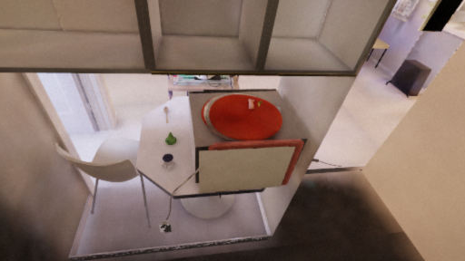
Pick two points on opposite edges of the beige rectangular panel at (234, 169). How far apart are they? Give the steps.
Physical span ≈ 44.8 cm
Edges: (198, 171), (287, 167)
Span in pixels = √((287 - 198)² + (171 - 167)²) = 89 px
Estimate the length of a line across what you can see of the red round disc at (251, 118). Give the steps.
Physical span ≈ 37.7 cm
Edges: (208, 112), (282, 123)
Span in pixels = √((282 - 208)² + (123 - 112)²) = 75 px
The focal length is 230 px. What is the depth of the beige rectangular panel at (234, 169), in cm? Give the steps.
Depth = focal length × physical span / span in pixels = 230 × 44.8 / 89 = 115.8 cm
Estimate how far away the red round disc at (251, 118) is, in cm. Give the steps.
Depth = focal length × physical span / span in pixels = 230 × 37.7 / 75 = 115.6 cm
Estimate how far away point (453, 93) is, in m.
1.532
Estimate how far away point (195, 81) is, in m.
1.923
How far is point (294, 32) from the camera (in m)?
0.987
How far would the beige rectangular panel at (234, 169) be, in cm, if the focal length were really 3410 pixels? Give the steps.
Depth = focal length × physical span / span in pixels = 3410 × 44.8 / 89 = 1716.5 cm
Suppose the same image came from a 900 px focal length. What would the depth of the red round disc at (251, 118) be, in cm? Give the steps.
Depth = focal length × physical span / span in pixels = 900 × 37.7 / 75 = 452.4 cm
